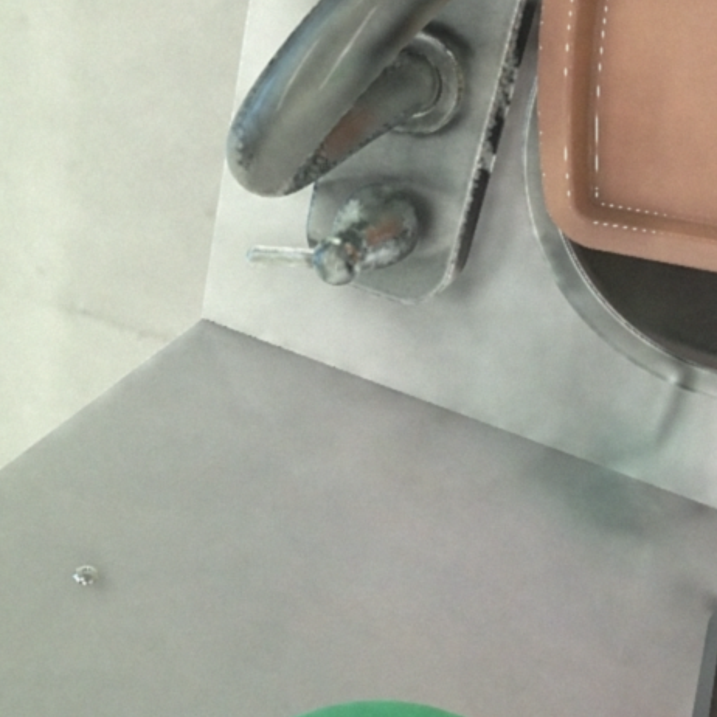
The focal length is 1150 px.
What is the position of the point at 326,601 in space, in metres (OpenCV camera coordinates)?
(-0.009, 0.069, 0.332)

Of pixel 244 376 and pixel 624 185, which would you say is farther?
pixel 244 376

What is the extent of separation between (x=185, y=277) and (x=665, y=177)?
680 mm

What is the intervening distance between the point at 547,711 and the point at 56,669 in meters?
0.13

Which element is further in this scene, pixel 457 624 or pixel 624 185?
pixel 624 185

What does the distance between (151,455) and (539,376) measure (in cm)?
14.2

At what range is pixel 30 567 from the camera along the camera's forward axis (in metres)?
0.32

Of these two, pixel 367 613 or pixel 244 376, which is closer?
pixel 367 613

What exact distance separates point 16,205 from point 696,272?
0.76 metres

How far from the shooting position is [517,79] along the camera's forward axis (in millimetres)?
378

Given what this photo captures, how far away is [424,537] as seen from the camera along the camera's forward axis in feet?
1.20

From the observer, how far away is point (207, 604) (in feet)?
1.05

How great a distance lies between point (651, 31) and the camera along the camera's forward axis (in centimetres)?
35.4

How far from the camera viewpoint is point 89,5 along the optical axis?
93.1 centimetres

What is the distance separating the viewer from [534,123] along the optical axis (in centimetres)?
38.1

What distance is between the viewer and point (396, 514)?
1.228 ft

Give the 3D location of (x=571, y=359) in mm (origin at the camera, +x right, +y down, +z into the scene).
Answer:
(77, 0, 411)
